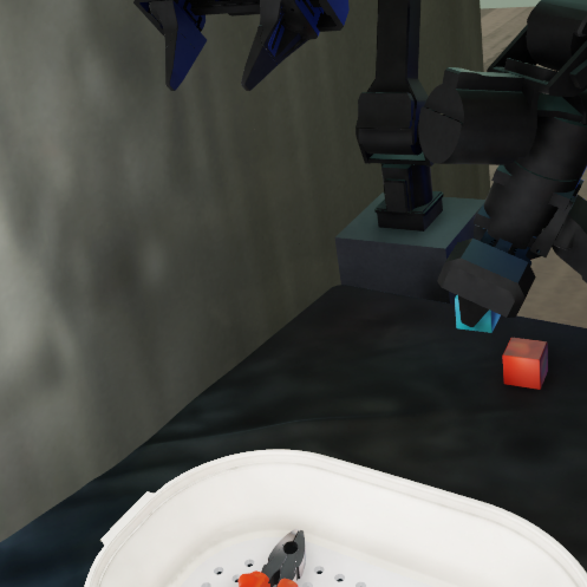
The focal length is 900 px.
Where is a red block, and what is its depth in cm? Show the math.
Pixel: (519, 351)
Opposite edges: (522, 387), (528, 339)
Apparent size = √((528 - 522)² + (387 - 339)²) = 48 px
Actual size ≈ 4.2 cm
Distance = focal length × actual size / apparent size = 900 × 4.2 / 48 = 78.8 cm
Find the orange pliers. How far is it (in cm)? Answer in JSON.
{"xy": [282, 558], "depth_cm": 61.8}
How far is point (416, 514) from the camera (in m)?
0.605
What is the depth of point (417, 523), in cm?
60.5
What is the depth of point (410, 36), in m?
1.018
